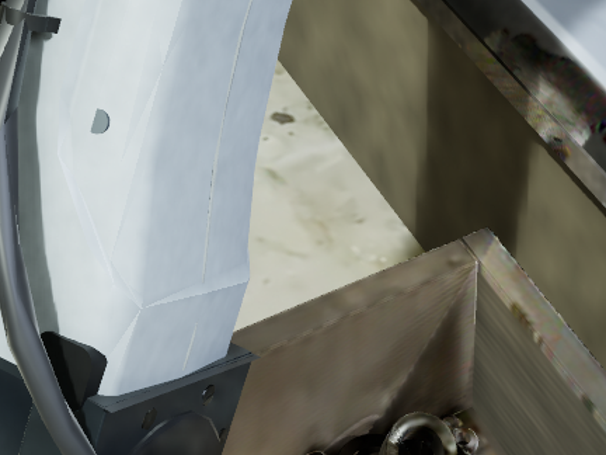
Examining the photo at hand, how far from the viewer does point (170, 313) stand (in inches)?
10.70

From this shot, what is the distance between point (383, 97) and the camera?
690 mm

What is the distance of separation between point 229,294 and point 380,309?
0.825 feet

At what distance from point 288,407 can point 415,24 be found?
6.78 inches

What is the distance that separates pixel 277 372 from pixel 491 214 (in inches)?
5.40

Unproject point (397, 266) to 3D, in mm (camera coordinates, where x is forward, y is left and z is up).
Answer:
(546, -32, -13)

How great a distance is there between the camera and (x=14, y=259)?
24.8 centimetres

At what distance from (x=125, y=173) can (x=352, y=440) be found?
1.088 ft

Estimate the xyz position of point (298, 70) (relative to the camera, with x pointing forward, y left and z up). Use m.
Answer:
(0.775, 0.002, 0.076)

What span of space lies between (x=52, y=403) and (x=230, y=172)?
57mm

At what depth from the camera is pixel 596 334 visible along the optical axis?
58.5cm

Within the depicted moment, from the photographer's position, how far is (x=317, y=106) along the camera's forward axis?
30.20 inches

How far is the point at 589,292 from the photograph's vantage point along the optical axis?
1.898 ft

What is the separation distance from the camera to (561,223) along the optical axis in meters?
0.58

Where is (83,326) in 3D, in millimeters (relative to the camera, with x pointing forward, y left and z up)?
(260, 36, -16)

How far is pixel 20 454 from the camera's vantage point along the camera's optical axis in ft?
0.88

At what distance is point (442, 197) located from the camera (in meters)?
0.67
